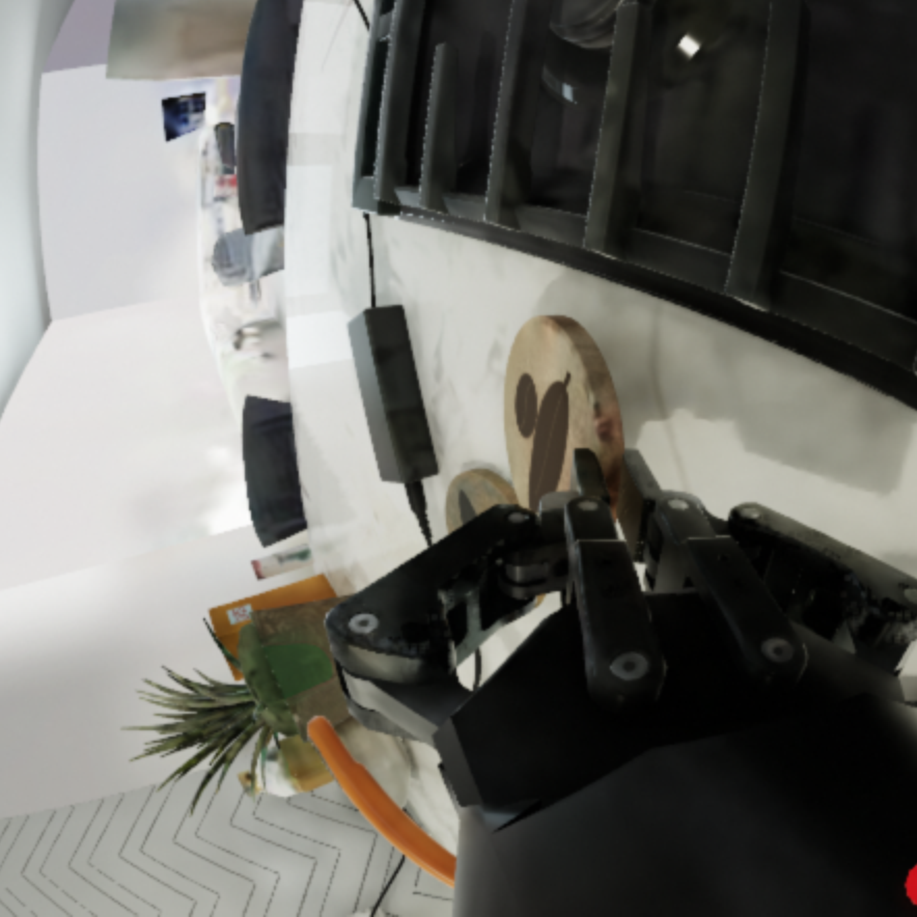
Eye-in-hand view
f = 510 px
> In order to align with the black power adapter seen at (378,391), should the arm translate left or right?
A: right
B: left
B
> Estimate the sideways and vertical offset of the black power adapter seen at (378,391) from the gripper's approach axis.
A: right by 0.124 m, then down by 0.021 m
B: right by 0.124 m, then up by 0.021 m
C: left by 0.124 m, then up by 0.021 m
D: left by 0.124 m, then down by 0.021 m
D
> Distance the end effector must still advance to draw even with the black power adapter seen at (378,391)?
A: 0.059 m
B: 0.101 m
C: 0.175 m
C
